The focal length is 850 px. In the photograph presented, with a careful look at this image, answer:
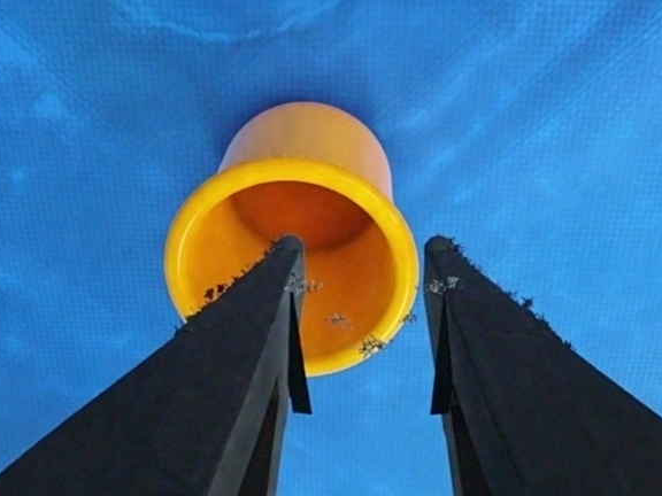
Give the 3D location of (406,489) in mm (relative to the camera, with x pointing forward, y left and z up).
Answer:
(318, -28, -91)

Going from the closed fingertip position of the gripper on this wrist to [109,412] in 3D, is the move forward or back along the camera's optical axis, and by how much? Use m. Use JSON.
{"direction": "back", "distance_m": 0.052}

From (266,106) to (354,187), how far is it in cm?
7.0

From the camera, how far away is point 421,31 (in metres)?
0.24

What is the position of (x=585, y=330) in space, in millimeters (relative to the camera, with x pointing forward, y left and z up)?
(281, -84, -27)

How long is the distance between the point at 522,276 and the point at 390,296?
81mm

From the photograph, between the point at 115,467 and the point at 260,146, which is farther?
the point at 260,146

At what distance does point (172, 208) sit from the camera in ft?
0.87

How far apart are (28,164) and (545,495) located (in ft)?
0.70

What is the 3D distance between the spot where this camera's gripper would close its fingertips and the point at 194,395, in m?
0.06

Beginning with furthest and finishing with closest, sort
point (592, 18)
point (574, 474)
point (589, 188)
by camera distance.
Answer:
point (589, 188) > point (592, 18) > point (574, 474)

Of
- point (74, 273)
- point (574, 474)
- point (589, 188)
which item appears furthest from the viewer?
point (74, 273)

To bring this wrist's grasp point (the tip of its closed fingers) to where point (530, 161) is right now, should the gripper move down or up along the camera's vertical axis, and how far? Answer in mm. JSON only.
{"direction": "up", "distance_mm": 31}

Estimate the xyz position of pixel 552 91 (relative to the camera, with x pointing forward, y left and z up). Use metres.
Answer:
(0.242, -0.063, 0.045)

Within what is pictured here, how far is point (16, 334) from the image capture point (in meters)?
0.29

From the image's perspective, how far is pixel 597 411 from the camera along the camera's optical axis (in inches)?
3.94

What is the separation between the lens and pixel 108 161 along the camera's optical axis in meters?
0.26

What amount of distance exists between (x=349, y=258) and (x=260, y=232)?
3.0 centimetres

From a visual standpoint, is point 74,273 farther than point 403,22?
Yes

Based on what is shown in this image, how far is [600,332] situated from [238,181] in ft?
0.49

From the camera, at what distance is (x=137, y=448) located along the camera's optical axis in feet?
0.31

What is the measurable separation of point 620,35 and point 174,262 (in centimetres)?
13.6

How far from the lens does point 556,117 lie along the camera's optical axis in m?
0.25

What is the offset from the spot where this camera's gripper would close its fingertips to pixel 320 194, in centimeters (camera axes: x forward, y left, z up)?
(9.8, 0.9, 2.1)

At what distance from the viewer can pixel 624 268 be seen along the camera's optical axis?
0.882 ft

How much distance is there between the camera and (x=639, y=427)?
97mm

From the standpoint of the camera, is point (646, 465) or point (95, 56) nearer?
point (646, 465)
